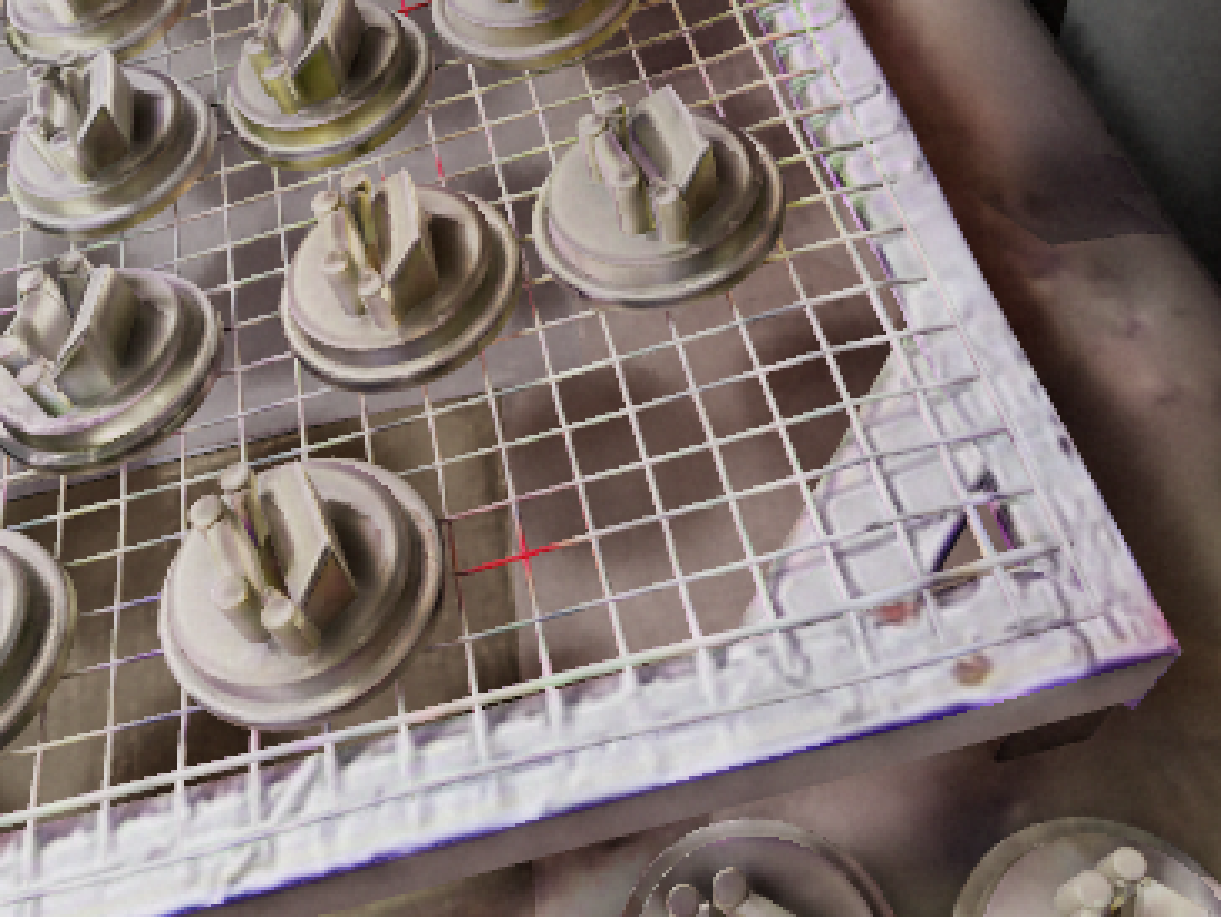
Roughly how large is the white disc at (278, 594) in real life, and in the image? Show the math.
Physical size ≈ 6.4 cm
Opposite edges: (161, 594), (448, 594)
Apparent size = 448 − 161 = 287 px
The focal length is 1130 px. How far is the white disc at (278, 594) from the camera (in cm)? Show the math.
Distance = focal length × physical size ÷ apparent size = 1130 × 6.4 ÷ 287 = 25.2 cm
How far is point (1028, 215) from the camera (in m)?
0.37
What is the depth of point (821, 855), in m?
0.27
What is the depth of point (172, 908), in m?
0.23
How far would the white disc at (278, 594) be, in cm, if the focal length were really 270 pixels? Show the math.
Distance = focal length × physical size ÷ apparent size = 270 × 6.4 ÷ 287 = 6.0 cm
